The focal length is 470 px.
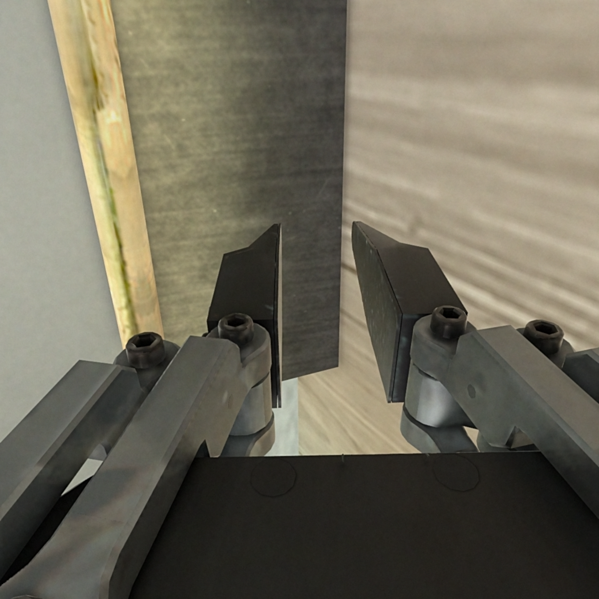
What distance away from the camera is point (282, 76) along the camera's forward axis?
162mm

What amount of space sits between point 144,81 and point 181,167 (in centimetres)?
2.9

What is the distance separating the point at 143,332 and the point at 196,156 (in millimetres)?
114

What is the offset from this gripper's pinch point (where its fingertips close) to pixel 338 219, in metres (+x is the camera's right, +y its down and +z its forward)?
(0.011, -0.013, 0.059)

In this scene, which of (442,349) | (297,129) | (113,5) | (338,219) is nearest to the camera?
(442,349)

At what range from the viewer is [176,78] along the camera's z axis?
0.15 metres

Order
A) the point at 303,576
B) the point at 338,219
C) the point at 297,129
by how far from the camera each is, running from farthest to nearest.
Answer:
the point at 338,219 → the point at 297,129 → the point at 303,576

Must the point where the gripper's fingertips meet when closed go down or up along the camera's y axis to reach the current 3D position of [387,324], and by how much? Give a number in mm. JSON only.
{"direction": "down", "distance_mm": 24}

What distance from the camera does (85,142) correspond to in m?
0.15

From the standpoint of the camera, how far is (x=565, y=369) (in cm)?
6.1

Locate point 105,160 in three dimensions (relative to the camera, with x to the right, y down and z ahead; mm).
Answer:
(-63, -45, 152)

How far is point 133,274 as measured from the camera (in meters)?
0.17

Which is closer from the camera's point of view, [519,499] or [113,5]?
[519,499]

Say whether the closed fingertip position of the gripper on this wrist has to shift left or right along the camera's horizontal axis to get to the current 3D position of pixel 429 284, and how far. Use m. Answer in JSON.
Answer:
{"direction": "right", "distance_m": 0.019}

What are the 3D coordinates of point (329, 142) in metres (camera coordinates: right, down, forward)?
(0.011, -0.059, 0.177)

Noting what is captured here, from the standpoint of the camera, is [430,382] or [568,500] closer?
[568,500]

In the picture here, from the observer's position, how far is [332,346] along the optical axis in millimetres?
226

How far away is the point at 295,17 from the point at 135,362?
13.7 centimetres

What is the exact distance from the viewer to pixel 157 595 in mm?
39

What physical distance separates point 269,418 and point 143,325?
12.2 centimetres

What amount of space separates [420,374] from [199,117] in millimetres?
126

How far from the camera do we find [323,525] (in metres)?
0.04

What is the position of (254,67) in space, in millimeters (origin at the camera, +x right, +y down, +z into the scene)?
(-15, -78, 158)

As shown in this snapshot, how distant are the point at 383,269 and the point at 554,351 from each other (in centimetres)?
3.5

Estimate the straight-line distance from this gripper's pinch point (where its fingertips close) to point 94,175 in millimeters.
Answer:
78

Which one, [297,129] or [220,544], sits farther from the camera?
[297,129]

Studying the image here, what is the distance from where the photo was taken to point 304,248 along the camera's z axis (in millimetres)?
196
